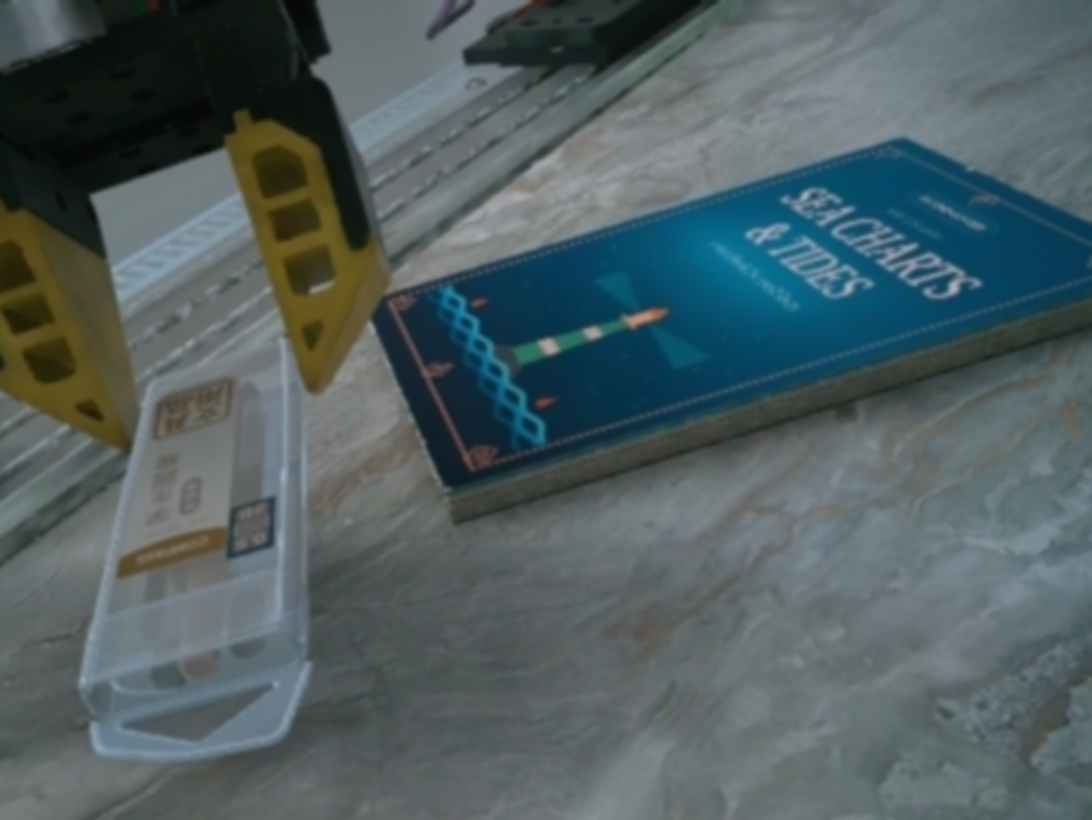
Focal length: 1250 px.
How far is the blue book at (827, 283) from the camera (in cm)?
37.2
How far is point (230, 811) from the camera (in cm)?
26.2
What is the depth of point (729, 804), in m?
0.232
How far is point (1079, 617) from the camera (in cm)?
24.9
